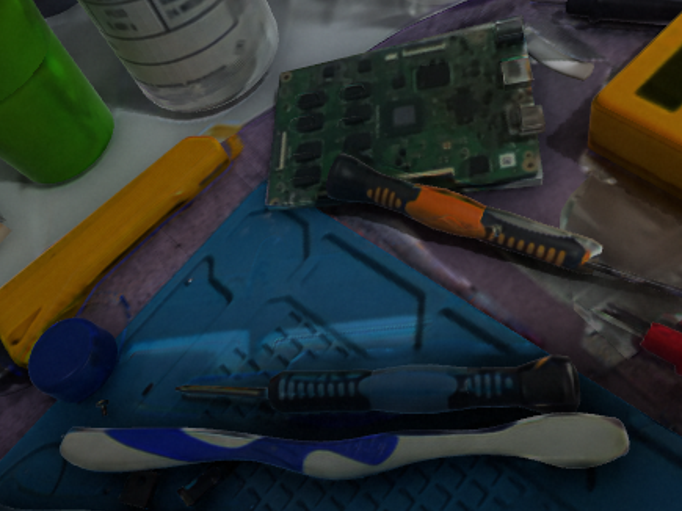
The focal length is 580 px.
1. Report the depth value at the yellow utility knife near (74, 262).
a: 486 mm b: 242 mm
b
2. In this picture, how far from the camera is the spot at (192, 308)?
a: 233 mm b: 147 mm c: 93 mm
a
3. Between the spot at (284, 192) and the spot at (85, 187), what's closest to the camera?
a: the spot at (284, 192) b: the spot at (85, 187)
a
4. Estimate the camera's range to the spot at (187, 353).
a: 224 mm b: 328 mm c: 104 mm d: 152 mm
a
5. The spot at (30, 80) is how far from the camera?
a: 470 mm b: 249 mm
b
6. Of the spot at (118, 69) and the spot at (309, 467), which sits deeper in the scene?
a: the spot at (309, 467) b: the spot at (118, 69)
b
